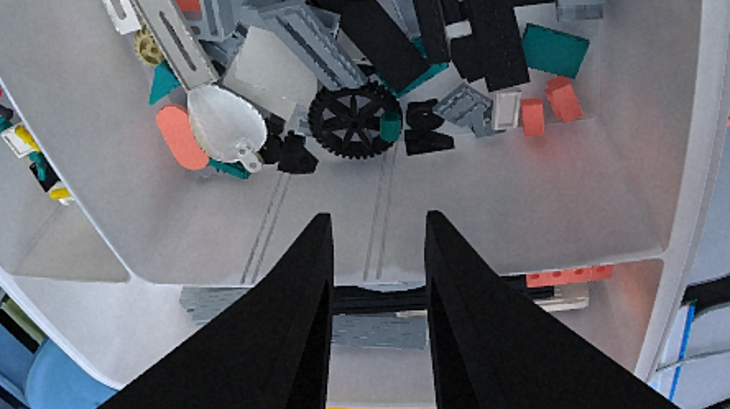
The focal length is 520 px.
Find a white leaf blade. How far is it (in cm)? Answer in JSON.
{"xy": [222, 124], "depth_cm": 21.5}
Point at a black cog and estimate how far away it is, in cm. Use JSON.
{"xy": [329, 101], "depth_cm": 19.9}
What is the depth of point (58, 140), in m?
0.157
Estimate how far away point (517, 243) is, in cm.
16.1
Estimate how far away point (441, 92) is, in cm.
20.3
